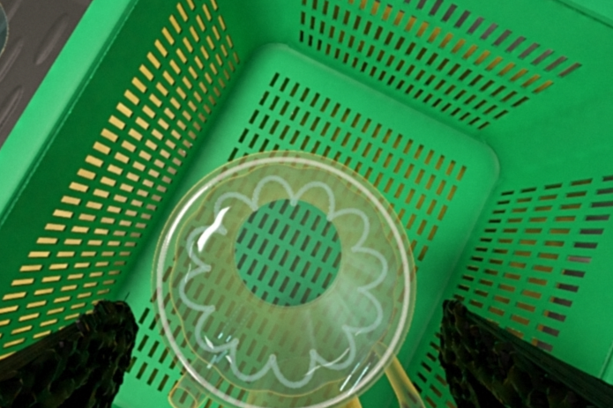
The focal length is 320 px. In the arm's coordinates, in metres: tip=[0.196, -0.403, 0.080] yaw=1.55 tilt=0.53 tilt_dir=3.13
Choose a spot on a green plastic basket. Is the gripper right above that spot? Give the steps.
Green plastic basket: at (589, 122)
Where the gripper would land: (288, 270)
Error right in the picture ≈ 0.160 m
Error up in the picture ≈ 0.084 m
Picture right, in the arm's axes = (cos(yaw), sin(yaw)) = (cos(1.55), sin(1.55)) = (0.021, 1.000)
Picture up, in the arm's axes = (-sin(yaw), cos(yaw)) = (-1.000, 0.021)
Move = error right · picture right + error up · picture up = 0.160 · (0.021, 1.000) + 0.084 · (-1.000, 0.021) = (-0.081, 0.162) m
Goal = tip + move = (0.196, -0.403) + (-0.081, 0.162) = (0.115, -0.241) m
Length of the move = √((-0.081)² + 0.162²) = 0.181 m
Lined up (within 0.02 m)? 0.181 ≥ 0.02, so no
